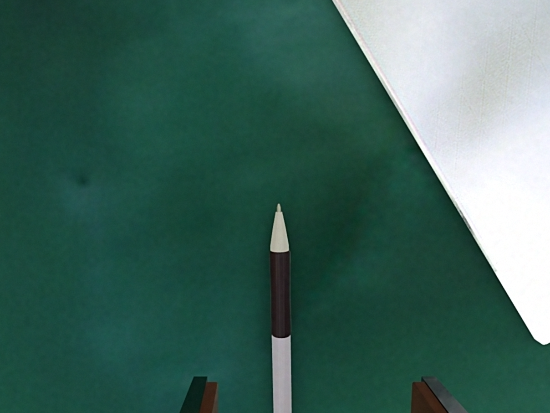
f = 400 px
From the hand camera, give the point at (438, 176)'s vertical offset from the gripper centerline. I need it in cm. Count down as positive. -6.0
How far is the white pen at (283, 374) from my fingertips, in cm? 6.8
how much to nudge the hand left or right for the point at (438, 176)
I need it in cm. Count left as positive. -6.2
I'd like to know the vertical offset, gripper frame, from my fingers' line to the point at (547, 107). I need it in cm. Positive means down. -8.8
